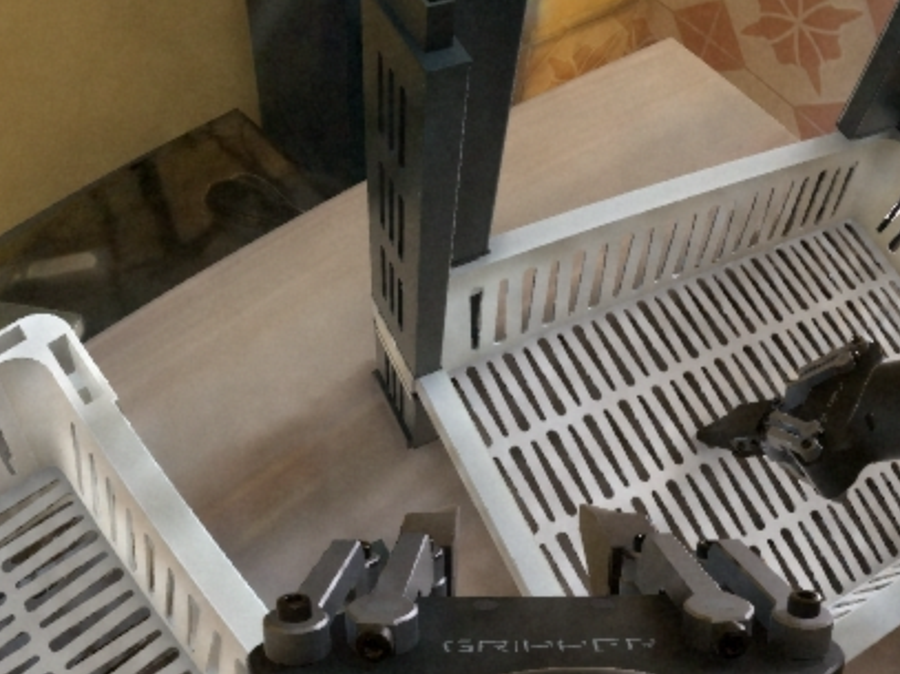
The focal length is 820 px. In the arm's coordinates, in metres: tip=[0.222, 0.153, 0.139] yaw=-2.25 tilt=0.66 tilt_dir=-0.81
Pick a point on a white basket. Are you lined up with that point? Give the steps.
White basket: at (14, 374)
Spot straight below the gripper: (460, 649)
Offset right in the picture ≈ -0.220 m
Offset up in the picture ≈ 0.089 m
Picture right, in the arm's axes = (cos(yaw), sin(yaw)) = (cos(-2.25), sin(-2.25)) = (-0.628, -0.778)
Picture up, in the arm's axes = (-sin(yaw), cos(yaw)) = (0.778, -0.628)
Move = offset right × picture right + offset up × picture up = -0.220 × (-0.628, -0.778) + 0.089 × (0.778, -0.628) = (0.207, 0.115) m
Target = tip + move = (0.222, 0.153) + (0.207, 0.115) = (0.429, 0.268) m
Length of the move = √(0.207² + 0.115²) = 0.237 m
Lined up (within 0.02 m)? 0.237 ≥ 0.02, so no
